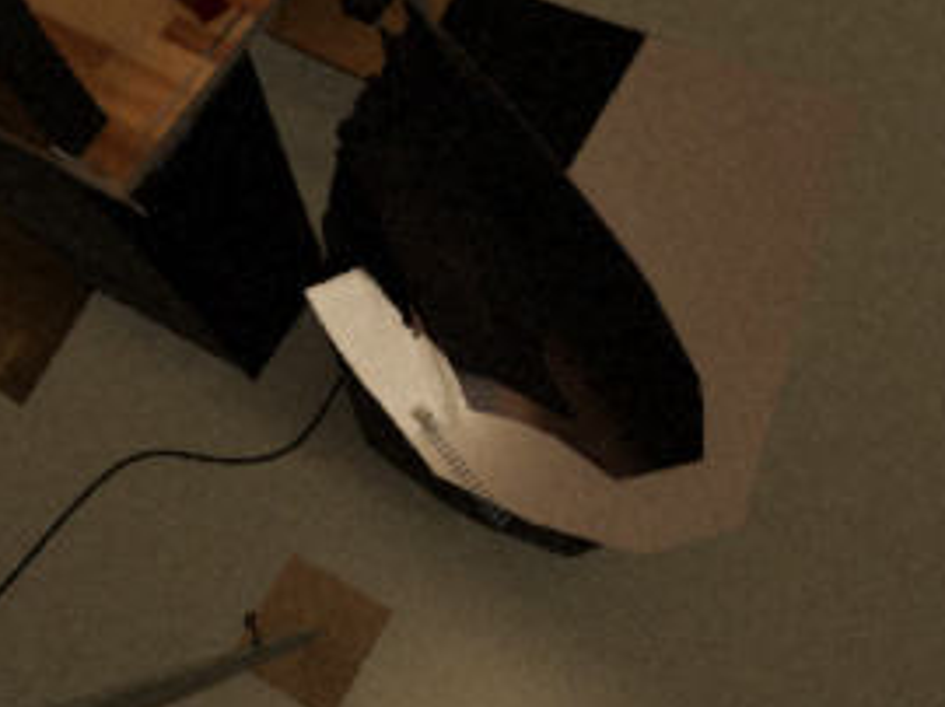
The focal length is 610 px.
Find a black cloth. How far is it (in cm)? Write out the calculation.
Pixel: (435, 222)
Edge pixels: (353, 108), (685, 465)
Size in the image = √((685 − 353)² + (465 − 108)²) = 488 px
True size ≈ 41.2 cm
Depth = focal length × true size / size in the image = 610 × 41.2 / 488 = 51.5 cm
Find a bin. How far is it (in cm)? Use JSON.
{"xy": [596, 92], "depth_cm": 59.1}
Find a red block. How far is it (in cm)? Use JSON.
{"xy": [201, 8], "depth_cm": 52.7}
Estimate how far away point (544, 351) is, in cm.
49.3
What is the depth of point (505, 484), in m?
0.49
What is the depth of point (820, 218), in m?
0.56
